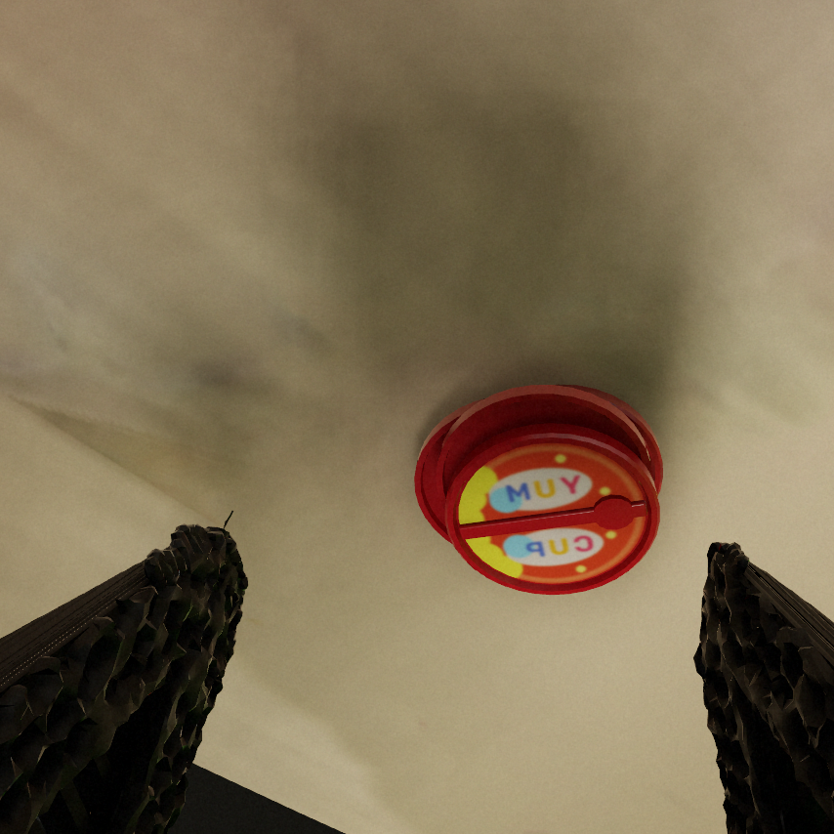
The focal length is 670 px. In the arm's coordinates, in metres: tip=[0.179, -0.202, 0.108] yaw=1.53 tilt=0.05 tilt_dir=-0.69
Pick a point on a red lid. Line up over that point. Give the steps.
Red lid: at (527, 533)
Where the gripper would land: (493, 358)
Offset right in the picture ≈ 0.011 m
Offset up in the picture ≈ -0.038 m
Picture right, in the arm's axes = (cos(yaw), sin(yaw)) = (cos(1.53), sin(1.53)) = (0.041, 0.999)
Picture up, in the arm's axes = (-sin(yaw), cos(yaw)) = (-0.999, 0.041)
Move = offset right · picture right + offset up · picture up = 0.011 · (0.041, 0.999) + (-0.038) · (-0.999, 0.041) = (0.038, 0.009) m
Goal = tip + move = (0.179, -0.202) + (0.038, 0.009) = (0.217, -0.193) m
Distance to move = √(0.038² + 0.009²) = 0.039 m
Already lined up (within 0.02 m)? 0.039 ≥ 0.02, so no
